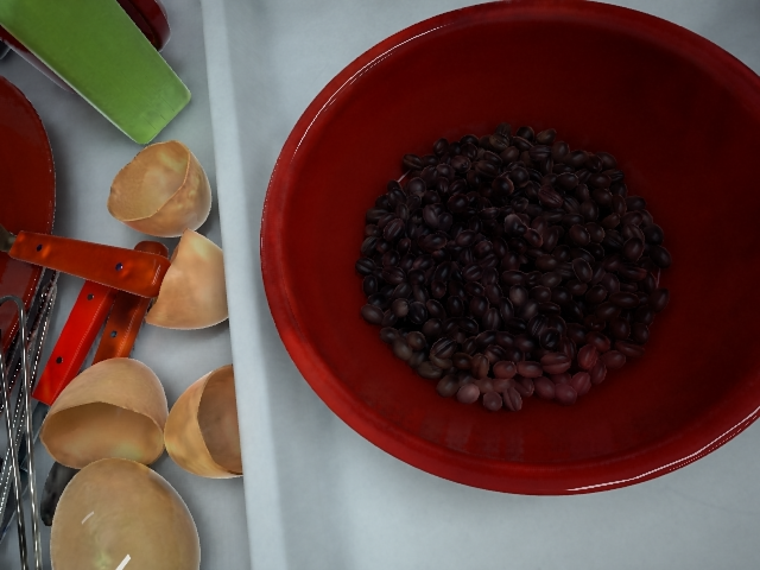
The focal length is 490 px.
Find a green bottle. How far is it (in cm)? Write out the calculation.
Location: (89, 50)
Edge pixels: (66, 83), (127, 14)
Apparent size = sqrt((127 - 66)^2 + (83 - 14)^2) = 92 px
True size: about 4.1 cm
Depth = focal length * true size / apparent size = 490 * 4.1 / 92 = 21.8 cm
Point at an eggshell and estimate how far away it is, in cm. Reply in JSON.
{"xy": [166, 177], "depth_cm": 23.9}
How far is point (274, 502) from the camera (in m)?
0.16
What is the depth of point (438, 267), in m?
0.19
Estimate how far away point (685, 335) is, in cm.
15.9
